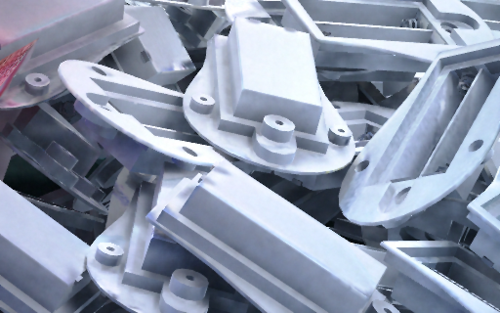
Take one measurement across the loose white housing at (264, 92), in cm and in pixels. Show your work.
Physical span ≈ 4.8 cm
Endpoints: (199, 71), (342, 119)
Span in pixels = √((342 − 199)² + (119 − 71)²) = 151 px
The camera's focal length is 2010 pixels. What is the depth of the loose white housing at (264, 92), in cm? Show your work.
Depth = focal length × physical span ÷ span in pixels = 2010 × 4.8 ÷ 151 = 63.9 cm
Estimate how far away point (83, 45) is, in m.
0.62
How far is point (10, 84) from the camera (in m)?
0.60
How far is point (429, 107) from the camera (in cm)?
62.7
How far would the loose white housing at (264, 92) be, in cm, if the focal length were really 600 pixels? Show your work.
Depth = focal length × physical span ÷ span in pixels = 600 × 4.8 ÷ 151 = 19.1 cm
